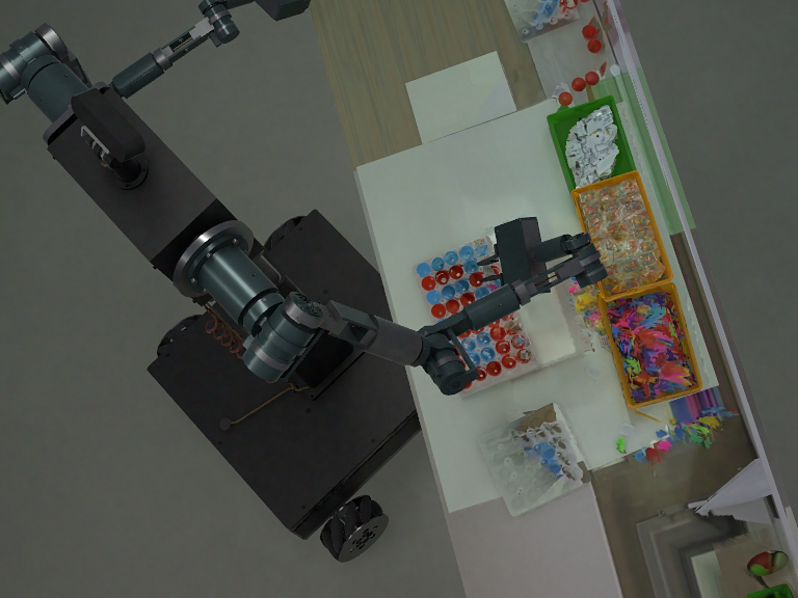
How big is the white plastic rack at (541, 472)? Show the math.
Actual size ≈ 17.2 cm
Edges: (494, 478), (574, 440)
Size in the image = sqrt((574 - 494)^2 + (478 - 440)^2) = 89 px
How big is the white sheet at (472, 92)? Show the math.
Actual size ≈ 20.8 cm
Edges: (413, 113), (506, 80)
Size in the image = sqrt((506 - 413)^2 + (113 - 80)^2) = 99 px
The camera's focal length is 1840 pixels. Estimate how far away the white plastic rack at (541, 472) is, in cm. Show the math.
Depth = focal length * actual size / size in the image = 1840 * 17.2 / 89 = 355.6 cm
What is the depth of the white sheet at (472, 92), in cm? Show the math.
Depth = focal length * actual size / size in the image = 1840 * 20.8 / 99 = 386.6 cm
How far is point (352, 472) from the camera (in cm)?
419.3
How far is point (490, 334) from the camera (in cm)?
366.6
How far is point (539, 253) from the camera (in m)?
3.514
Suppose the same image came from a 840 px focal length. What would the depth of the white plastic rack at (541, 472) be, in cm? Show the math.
Depth = focal length * actual size / size in the image = 840 * 17.2 / 89 = 162.3 cm
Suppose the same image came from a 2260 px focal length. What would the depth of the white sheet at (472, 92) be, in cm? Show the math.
Depth = focal length * actual size / size in the image = 2260 * 20.8 / 99 = 474.8 cm
